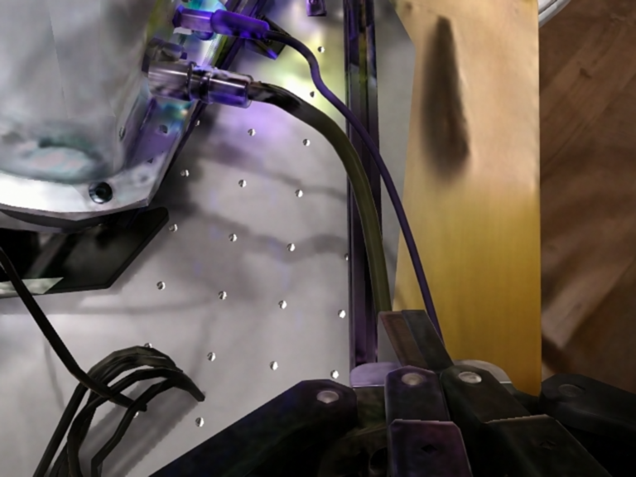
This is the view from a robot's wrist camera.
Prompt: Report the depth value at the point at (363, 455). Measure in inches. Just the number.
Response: 4.7

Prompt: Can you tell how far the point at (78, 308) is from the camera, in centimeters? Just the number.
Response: 37.8

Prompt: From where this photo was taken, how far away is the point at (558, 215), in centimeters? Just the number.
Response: 131.0

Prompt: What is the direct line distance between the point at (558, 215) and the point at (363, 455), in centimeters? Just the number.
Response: 130.0

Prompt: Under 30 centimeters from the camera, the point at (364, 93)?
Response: no

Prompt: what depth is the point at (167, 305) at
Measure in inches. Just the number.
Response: 15.3

